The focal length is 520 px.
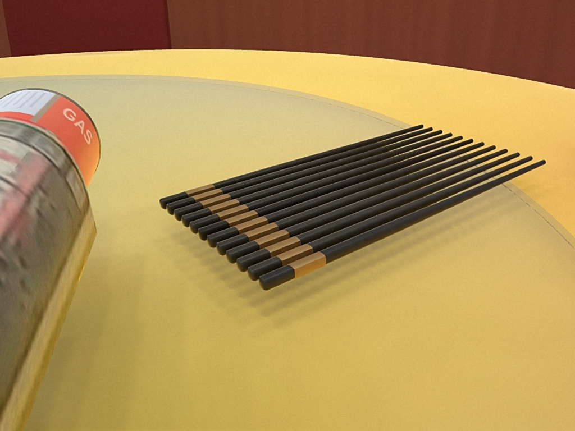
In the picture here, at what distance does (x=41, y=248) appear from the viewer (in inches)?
7.44

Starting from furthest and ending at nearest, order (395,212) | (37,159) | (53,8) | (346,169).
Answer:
(53,8) → (346,169) → (395,212) → (37,159)

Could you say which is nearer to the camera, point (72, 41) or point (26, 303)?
point (26, 303)

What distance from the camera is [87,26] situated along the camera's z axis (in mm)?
1342

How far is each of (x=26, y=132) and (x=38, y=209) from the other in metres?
0.049

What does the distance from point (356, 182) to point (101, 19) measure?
47.02 inches

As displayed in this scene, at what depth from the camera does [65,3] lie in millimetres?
1323

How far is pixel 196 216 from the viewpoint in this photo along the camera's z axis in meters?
0.331

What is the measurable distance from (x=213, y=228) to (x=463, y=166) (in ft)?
0.663

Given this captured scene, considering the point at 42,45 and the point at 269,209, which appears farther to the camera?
the point at 42,45

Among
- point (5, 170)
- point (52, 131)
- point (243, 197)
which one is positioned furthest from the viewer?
point (243, 197)

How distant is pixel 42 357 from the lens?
0.178 metres

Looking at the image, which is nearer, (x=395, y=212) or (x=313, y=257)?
(x=313, y=257)

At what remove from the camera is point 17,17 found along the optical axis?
52.46 inches

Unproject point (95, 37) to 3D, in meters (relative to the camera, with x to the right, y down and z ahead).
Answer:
(-0.497, -0.462, 1.350)

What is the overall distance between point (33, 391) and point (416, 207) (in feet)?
0.809

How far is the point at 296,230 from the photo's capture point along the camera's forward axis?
12.24 inches

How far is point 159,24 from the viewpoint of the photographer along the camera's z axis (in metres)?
1.342

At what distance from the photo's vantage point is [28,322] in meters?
0.169

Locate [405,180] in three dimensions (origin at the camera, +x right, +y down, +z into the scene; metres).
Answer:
(0.085, -0.025, 0.377)

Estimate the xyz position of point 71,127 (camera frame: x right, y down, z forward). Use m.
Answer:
(-0.114, -0.047, 0.275)

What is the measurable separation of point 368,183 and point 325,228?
0.245 feet

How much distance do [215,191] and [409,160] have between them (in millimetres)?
155
